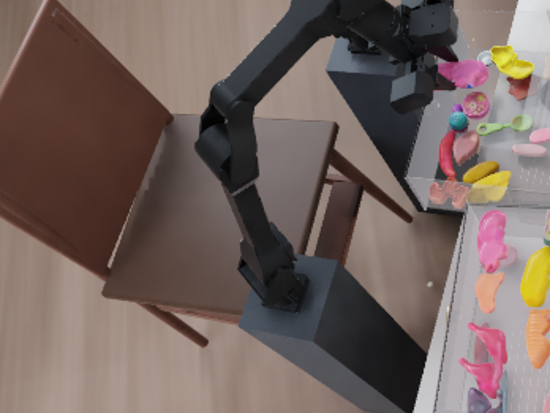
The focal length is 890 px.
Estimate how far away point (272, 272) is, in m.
1.340
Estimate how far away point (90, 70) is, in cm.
169.4
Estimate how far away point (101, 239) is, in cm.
177.9
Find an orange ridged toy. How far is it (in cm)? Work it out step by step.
Pixel: (534, 333)
Edges: (540, 310), (540, 367)
Size in the image = 367 - 310 = 57 px
Real size ≈ 7.5 cm
Distance = focal length · real size / size in the image = 890 · 7.5 / 57 = 117.1 cm
